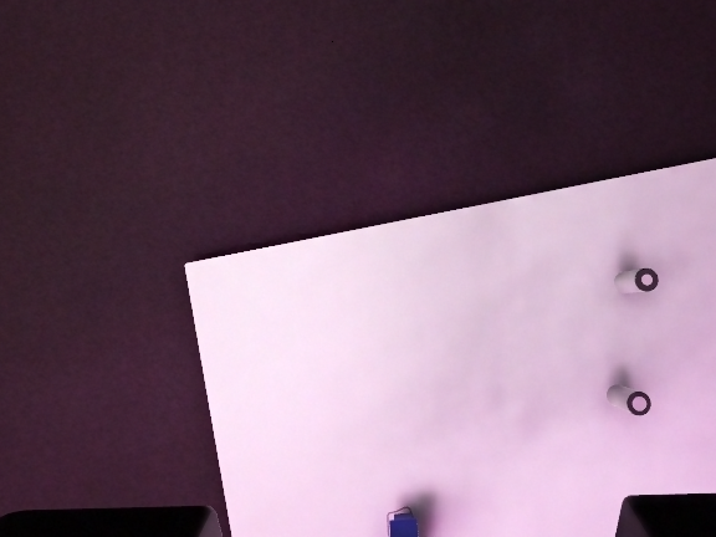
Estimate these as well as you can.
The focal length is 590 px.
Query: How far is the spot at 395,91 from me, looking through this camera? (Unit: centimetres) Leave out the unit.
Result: 22.6
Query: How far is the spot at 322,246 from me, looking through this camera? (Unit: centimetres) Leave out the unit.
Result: 21.6
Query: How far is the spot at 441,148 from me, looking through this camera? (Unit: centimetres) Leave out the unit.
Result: 22.3
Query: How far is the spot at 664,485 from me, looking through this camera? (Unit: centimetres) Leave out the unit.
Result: 20.3
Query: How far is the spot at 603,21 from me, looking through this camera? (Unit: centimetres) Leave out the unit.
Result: 22.3
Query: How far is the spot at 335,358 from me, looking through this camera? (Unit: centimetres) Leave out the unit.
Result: 21.3
